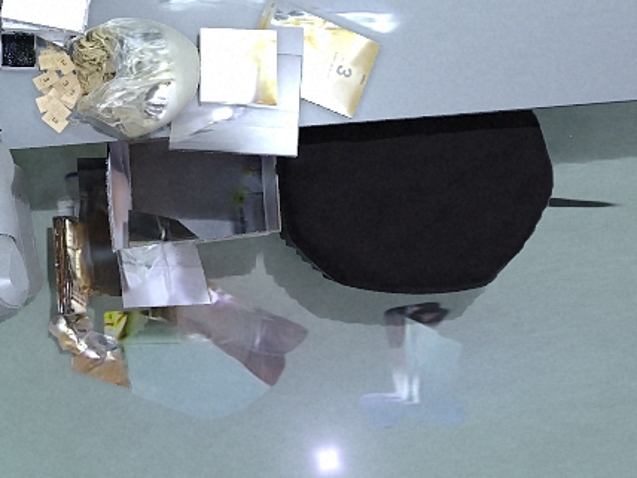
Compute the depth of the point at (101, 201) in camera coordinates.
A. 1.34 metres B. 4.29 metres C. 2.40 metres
C
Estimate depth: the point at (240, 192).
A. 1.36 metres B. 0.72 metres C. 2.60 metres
C
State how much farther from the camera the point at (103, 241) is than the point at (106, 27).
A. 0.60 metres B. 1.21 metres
A
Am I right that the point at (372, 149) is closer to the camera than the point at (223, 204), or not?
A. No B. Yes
B
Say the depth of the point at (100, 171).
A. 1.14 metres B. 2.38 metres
B
